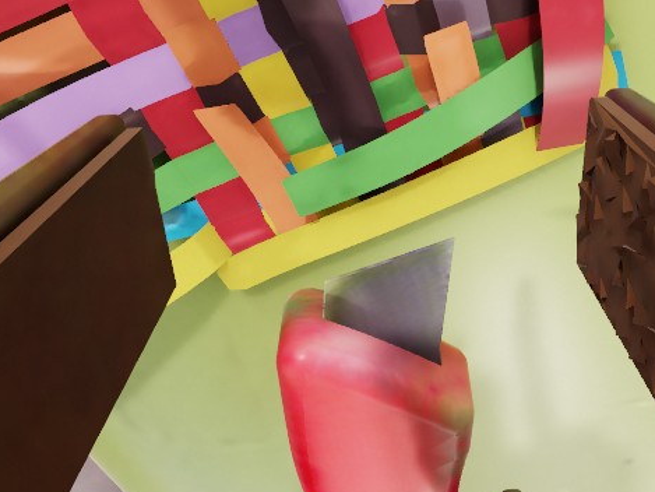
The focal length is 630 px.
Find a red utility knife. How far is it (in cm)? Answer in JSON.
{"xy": [411, 446], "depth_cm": 9.9}
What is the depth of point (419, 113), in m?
0.178
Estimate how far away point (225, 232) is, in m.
0.196
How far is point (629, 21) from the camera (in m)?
0.166
